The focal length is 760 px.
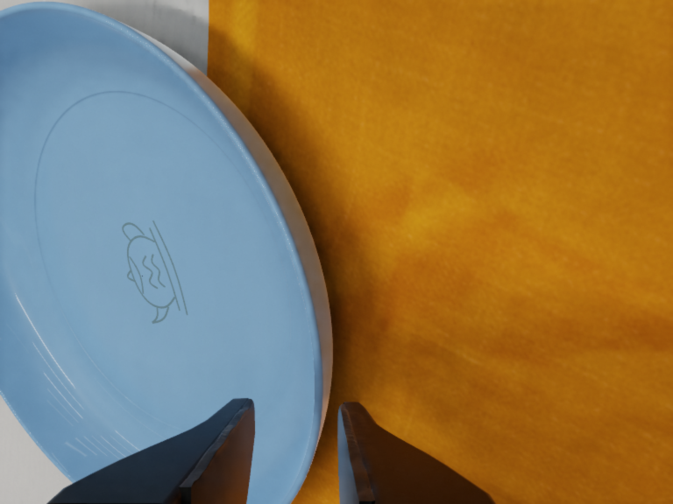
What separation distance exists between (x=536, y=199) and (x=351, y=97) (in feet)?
0.197

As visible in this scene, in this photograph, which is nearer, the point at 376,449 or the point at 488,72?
the point at 376,449

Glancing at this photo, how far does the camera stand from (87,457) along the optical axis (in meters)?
0.324

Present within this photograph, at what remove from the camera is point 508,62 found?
0.187m

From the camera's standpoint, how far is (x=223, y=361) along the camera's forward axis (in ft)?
0.914

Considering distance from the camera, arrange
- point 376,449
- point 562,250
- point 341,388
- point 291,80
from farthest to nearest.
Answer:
1. point 341,388
2. point 291,80
3. point 562,250
4. point 376,449

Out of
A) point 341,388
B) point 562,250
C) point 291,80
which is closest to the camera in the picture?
point 562,250

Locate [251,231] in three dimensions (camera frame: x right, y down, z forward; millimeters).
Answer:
(-28, -7, 249)

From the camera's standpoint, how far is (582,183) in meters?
0.187

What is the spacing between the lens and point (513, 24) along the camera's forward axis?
0.184 meters

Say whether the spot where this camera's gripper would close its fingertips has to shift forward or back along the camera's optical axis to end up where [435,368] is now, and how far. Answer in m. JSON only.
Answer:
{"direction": "forward", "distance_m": 0.035}

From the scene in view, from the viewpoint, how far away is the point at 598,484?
8.42 inches

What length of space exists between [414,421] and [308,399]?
36 millimetres

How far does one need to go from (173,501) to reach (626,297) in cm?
12.4

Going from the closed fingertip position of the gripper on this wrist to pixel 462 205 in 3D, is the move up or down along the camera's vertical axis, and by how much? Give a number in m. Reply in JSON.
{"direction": "up", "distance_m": 0.067}

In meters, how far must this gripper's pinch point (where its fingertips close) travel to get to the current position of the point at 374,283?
0.060

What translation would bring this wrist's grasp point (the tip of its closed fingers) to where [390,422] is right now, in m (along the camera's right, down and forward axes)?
(0.028, 0.002, 0.049)

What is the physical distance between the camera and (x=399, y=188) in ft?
0.709

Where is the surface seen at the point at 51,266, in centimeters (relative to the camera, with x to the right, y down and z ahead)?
(-12.3, 0.6, 32.5)

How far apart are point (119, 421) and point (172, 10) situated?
177mm

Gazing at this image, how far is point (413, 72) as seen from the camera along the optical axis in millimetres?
203

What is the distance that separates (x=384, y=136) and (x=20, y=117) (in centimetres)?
16.2

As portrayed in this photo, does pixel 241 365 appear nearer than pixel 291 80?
No

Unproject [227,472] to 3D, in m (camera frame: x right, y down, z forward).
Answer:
(-0.023, 0.047, 0.160)

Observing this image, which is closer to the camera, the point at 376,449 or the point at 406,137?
the point at 376,449

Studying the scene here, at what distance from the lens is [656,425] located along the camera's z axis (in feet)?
0.652

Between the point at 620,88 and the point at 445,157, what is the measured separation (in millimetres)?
49
